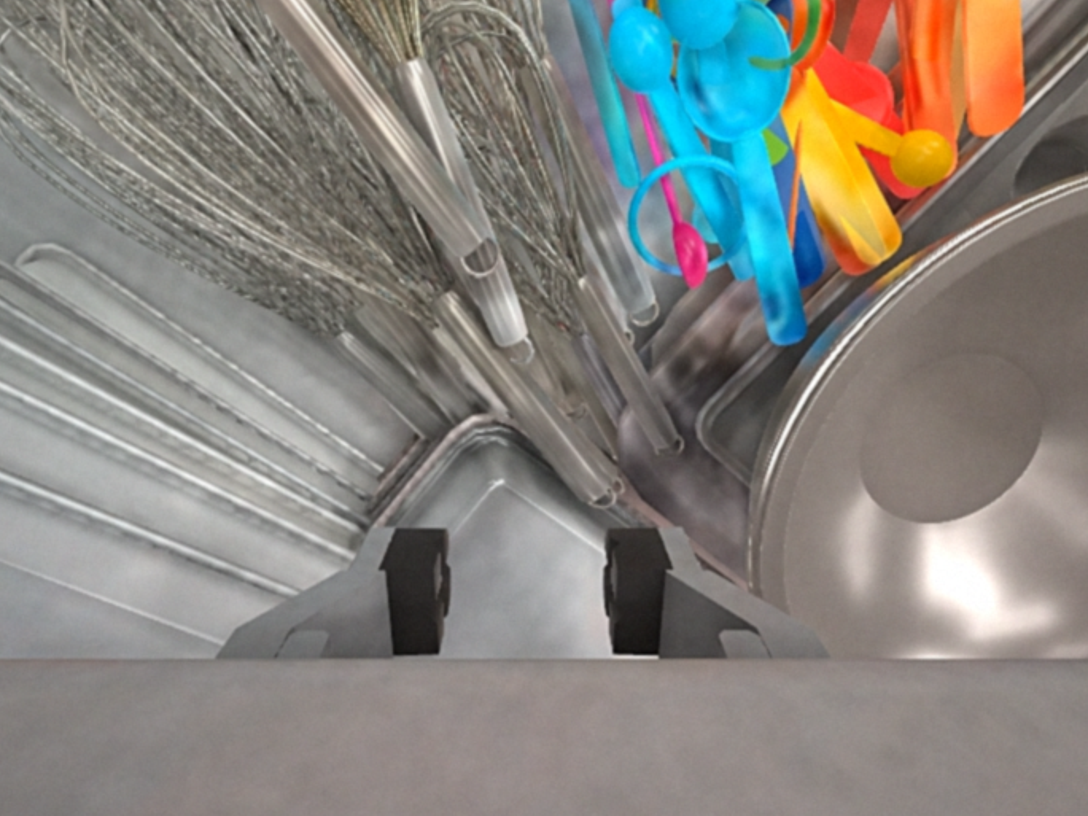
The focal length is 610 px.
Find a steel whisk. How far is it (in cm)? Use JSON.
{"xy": [352, 85], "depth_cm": 17.6}
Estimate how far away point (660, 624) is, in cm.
10.6
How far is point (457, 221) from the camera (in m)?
0.200
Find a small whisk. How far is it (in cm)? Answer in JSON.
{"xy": [578, 282], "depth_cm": 26.3}
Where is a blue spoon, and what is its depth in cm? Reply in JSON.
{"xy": [710, 7], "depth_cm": 20.2}
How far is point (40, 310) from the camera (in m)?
0.281
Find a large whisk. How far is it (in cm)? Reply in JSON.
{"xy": [447, 309], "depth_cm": 23.8}
